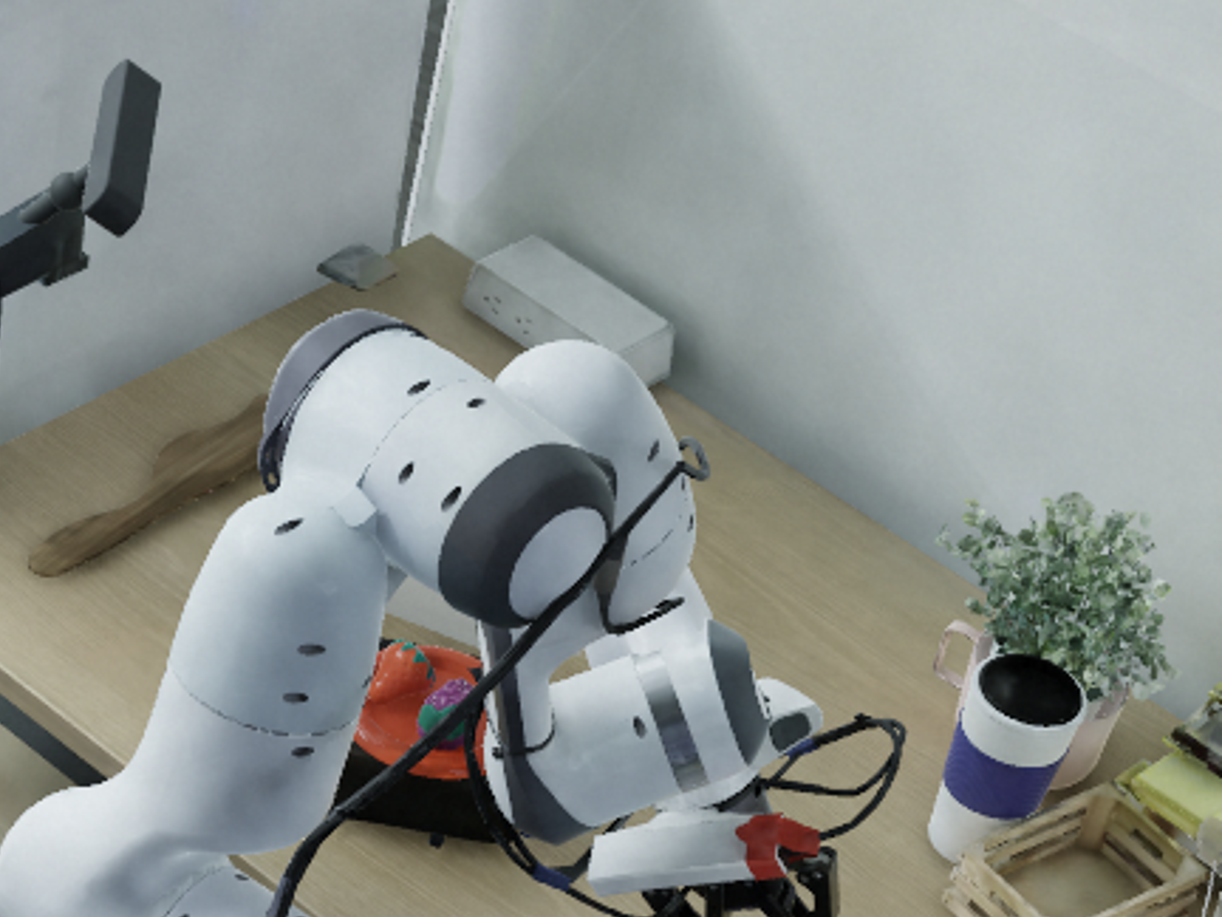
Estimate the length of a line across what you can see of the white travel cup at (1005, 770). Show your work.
True span ≈ 7.9 cm
Endpoints: (948, 752), (1048, 784)
Span in pixels = √((1048 - 948)² + (784 - 752)²) = 105 px
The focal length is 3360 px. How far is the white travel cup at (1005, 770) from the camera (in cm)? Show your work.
Distance from the camera = focal length × true span / span in pixels = 3360 × 7.9 / 105 = 252.8 cm
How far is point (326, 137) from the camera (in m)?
2.987
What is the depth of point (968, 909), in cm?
256.0
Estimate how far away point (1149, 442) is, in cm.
272.8
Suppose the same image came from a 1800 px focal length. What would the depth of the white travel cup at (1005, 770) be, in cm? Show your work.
Distance from the camera = focal length × true span / span in pixels = 1800 × 7.9 / 105 = 135.4 cm
